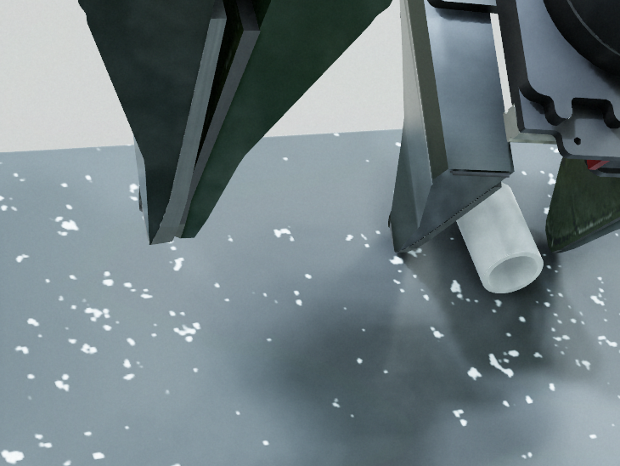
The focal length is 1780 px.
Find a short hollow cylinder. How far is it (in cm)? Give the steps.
Position in the image: (487, 231)
Opposite edges: (470, 254), (528, 228)
Size in pixels = sqrt((528 - 470)^2 + (254 - 228)^2) = 64 px
True size ≈ 2.1 cm
Depth = focal length * true size / size in pixels = 1780 * 2.1 / 64 = 58.4 cm
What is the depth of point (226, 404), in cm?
50.9
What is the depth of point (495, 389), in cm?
55.4
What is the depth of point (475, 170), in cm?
50.5
